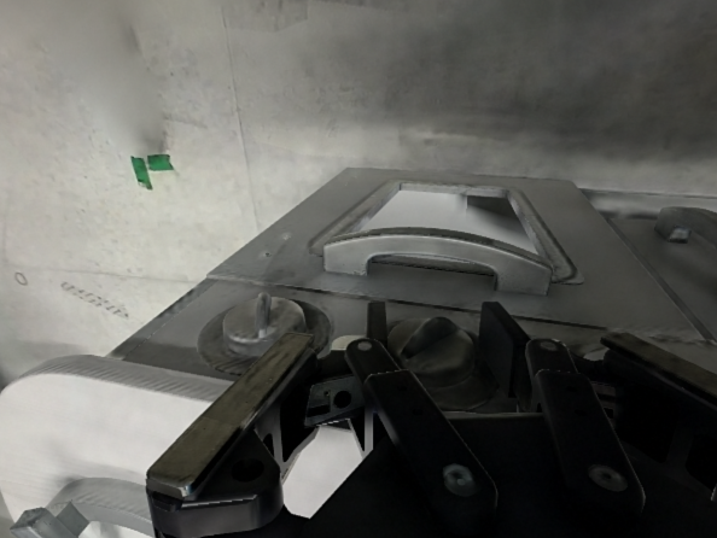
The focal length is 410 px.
### What's the camera's distance to pixel (296, 491)? No need to be exact.
Looks like 15 cm.

### Which is nearer in depth, pixel (304, 481) or pixel (60, 524)?
I'd say pixel (304, 481).

### At what distance from the camera does the oven door at pixel (450, 234) appear? No need to be exact.
Approximately 22 cm.

### distance from pixel (231, 530) to the oven door at pixel (450, 234)? No need to be exact.
Roughly 17 cm.

### So how far away from us is pixel (231, 530) in this picture? No need to be exact.
Close to 7 cm.

### distance camera pixel (392, 434)
No need to be exact.
Around 8 cm.

### How far is pixel (296, 491) away from pixel (314, 411)? No need to be exact.
5 cm

